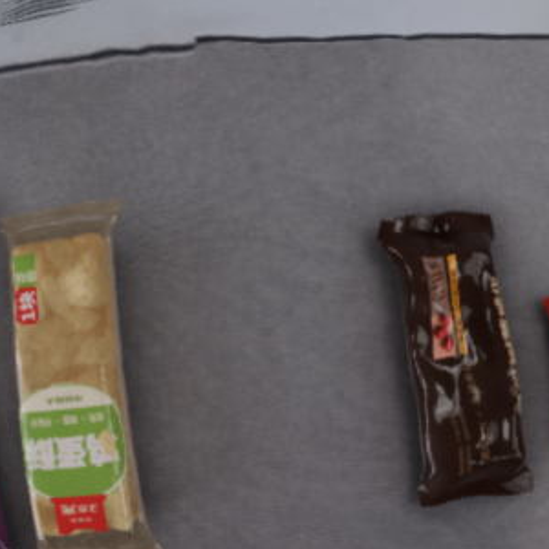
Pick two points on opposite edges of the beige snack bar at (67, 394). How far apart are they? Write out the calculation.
Actual size ≈ 4.0 cm
Edge pixels: (18, 401), (126, 387)
Size in the image = sqrt((126 - 18)^2 + (401 - 387)^2) = 109 px
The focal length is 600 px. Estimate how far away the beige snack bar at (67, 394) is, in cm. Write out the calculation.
Depth = focal length * actual size / size in the image = 600 * 4.0 / 109 = 22.0 cm
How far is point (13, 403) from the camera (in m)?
0.24
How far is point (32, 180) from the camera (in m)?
0.26
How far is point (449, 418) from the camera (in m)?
0.21
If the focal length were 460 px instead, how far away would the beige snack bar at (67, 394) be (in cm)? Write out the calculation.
Depth = focal length * actual size / size in the image = 460 * 4.0 / 109 = 16.9 cm
